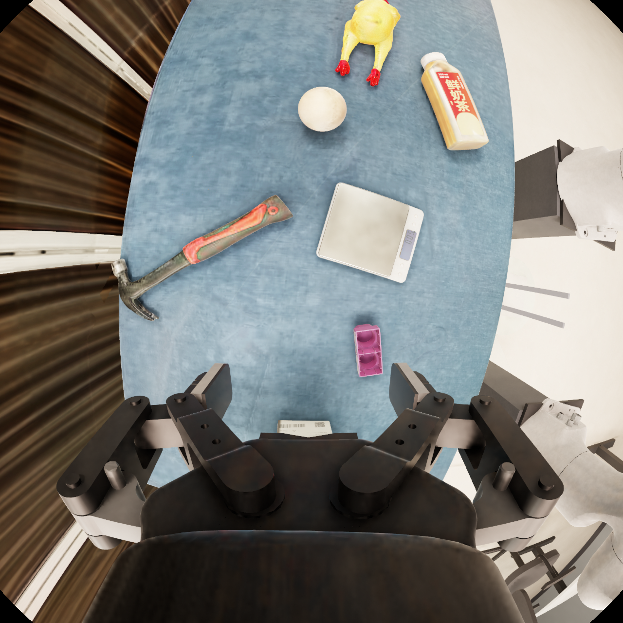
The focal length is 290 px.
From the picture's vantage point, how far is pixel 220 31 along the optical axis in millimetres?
305

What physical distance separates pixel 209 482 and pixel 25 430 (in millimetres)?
466

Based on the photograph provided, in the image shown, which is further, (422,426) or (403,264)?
(403,264)

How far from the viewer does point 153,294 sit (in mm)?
383

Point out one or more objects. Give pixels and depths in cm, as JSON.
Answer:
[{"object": "yellow rubber chicken", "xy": [370, 24], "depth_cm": 25.9}, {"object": "pale ball", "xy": [318, 109], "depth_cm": 28.7}, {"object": "beige bottle", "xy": [448, 113], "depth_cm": 29.8}, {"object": "purple holder", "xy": [363, 343], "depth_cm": 38.7}, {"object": "digital scale", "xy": [357, 227], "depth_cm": 35.0}]

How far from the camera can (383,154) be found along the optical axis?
0.35 m

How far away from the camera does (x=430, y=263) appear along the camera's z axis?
1.222ft

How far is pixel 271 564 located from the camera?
21 millimetres

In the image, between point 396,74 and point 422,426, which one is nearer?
point 422,426

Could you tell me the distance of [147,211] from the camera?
362 millimetres

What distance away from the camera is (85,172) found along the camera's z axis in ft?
1.24

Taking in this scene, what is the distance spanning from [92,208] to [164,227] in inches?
8.57

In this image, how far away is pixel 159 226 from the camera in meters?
0.37

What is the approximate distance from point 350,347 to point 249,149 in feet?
1.02

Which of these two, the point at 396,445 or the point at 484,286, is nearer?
the point at 396,445

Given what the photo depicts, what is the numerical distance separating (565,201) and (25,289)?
879 millimetres

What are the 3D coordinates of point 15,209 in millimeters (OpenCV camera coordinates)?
(-412, -143, 229)

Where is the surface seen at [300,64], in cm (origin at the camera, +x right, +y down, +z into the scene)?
(-1.7, -37.1, 32.2)
